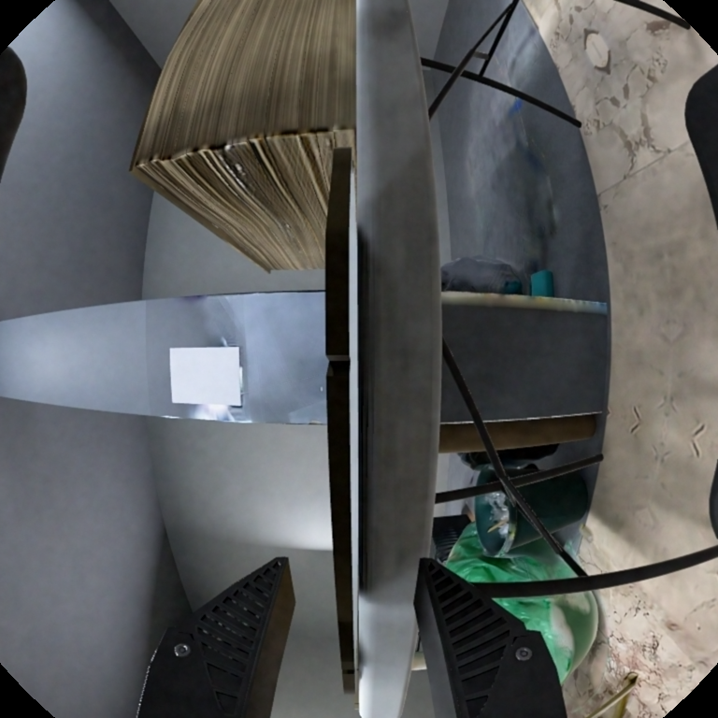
Along the optical axis, the spot at pixel (548,624) is offset behind the spot at pixel (511,654) by 47.0 cm.
Along the camera's viewing axis, the spot at pixel (508,280) is 121.0 cm out.
The nearer to the camera, of the spot at pixel (37,398) and the spot at pixel (246,691), is the spot at pixel (246,691).
